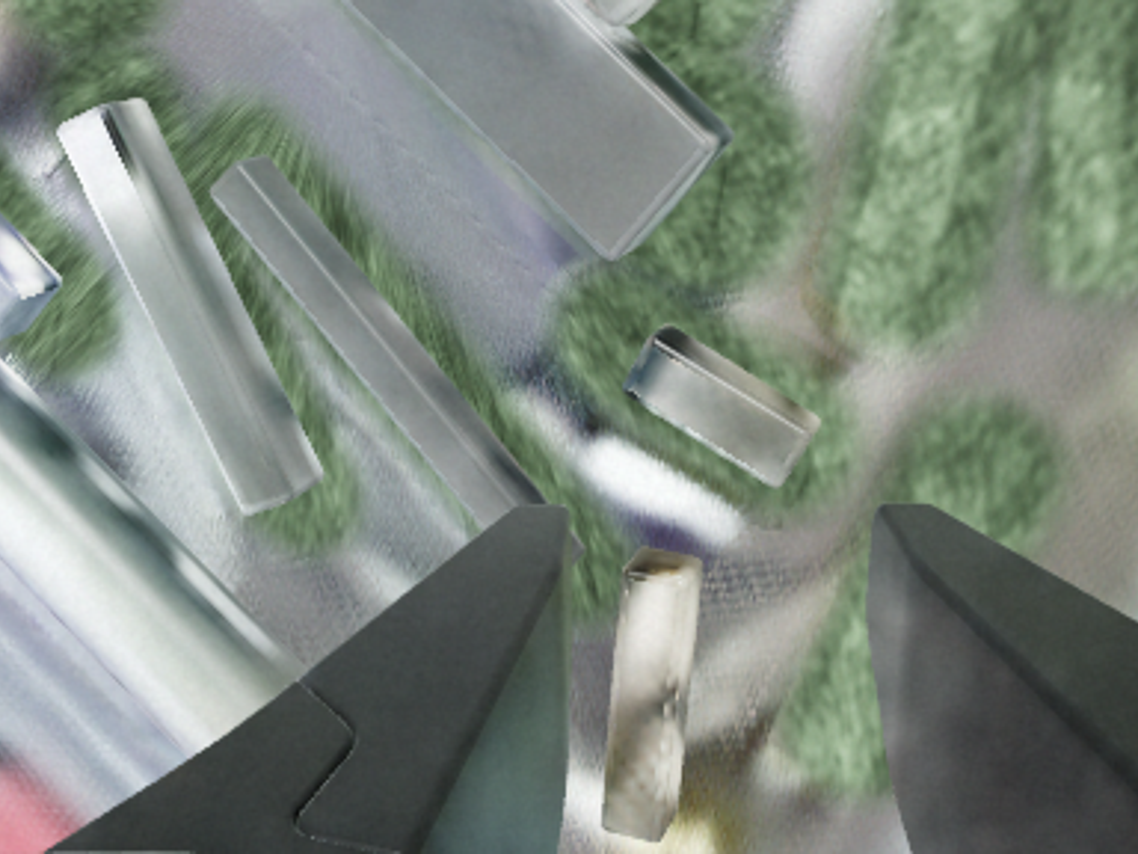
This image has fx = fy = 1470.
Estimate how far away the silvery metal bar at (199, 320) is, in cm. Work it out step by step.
Real size ≈ 5.6 cm
Edges: (96, 107), (287, 500)
Size in pixels = √((287 − 96)² + (500 − 107)²) = 437 px
Distance = focal length × real size / size in pixels = 1470 × 5.6 / 437 = 18.8 cm
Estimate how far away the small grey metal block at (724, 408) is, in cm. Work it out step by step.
Real size ≈ 2.3 cm
Edges: (640, 355), (799, 455)
Size in pixels = √((799 − 640)² + (455 − 355)²) = 188 px
Distance = focal length × real size / size in pixels = 1470 × 2.3 / 188 = 18.0 cm
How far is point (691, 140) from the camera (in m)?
0.164
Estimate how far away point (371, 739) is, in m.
0.069
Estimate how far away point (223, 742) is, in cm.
6.8
